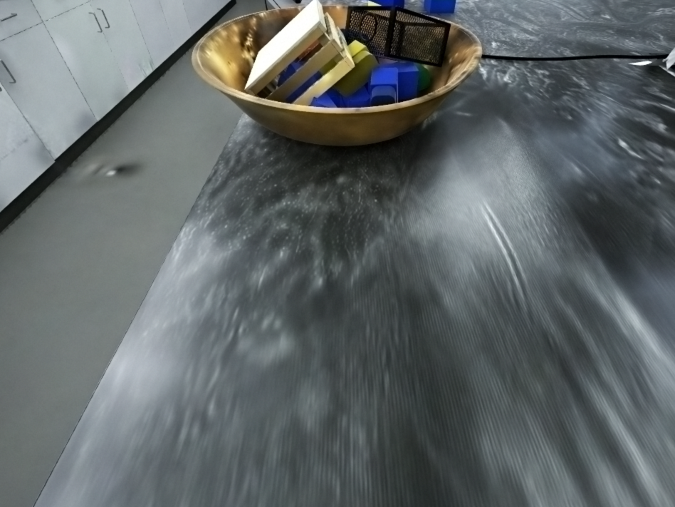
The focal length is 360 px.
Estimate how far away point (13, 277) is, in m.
1.431
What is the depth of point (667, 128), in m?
0.493
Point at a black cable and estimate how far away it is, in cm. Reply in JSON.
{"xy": [672, 56], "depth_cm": 59.6}
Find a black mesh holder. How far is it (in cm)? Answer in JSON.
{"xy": [391, 11], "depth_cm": 43.7}
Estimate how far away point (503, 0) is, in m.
1.008
